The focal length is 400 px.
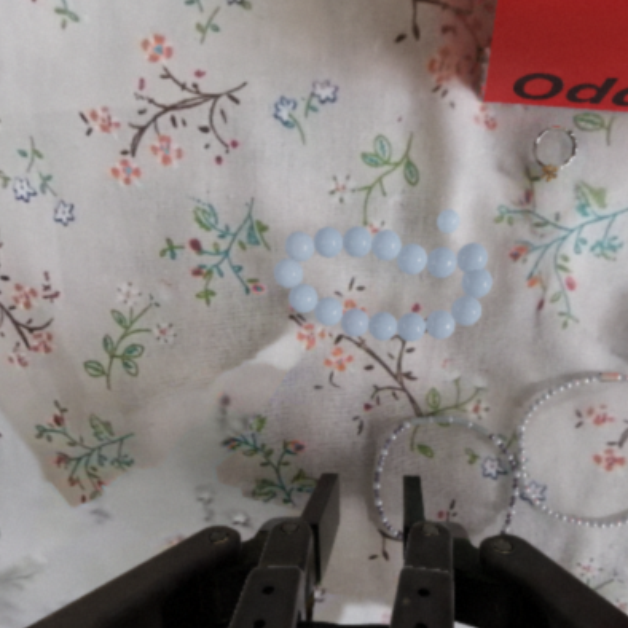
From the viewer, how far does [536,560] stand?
0.269 ft

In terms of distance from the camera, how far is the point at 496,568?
3.29 inches

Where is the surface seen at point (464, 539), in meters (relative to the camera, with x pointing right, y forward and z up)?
(0.044, 0.102, -0.065)

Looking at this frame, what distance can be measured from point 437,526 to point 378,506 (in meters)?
0.061

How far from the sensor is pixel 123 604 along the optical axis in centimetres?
8.4

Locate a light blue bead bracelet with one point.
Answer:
(300, 298)

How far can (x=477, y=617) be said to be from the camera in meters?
0.087

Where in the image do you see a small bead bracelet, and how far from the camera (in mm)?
(600, 378), 134 mm

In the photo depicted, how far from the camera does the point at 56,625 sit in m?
0.080

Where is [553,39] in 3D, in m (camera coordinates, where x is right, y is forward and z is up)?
(0.065, 0.110, 0.071)

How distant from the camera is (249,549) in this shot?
0.108m

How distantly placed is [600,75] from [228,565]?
0.175m

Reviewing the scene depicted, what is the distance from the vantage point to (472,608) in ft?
0.286

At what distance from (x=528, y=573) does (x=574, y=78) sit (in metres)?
0.142

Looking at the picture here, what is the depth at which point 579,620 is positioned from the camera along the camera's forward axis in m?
0.064
